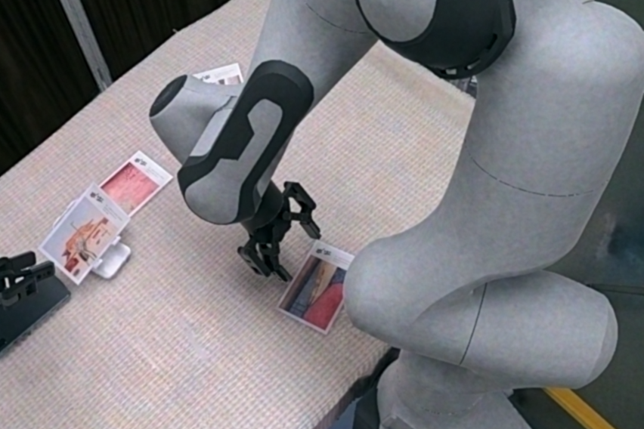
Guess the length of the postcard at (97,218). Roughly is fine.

14 cm

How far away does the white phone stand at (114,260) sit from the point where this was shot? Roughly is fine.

111 cm

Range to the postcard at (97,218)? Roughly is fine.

107 cm

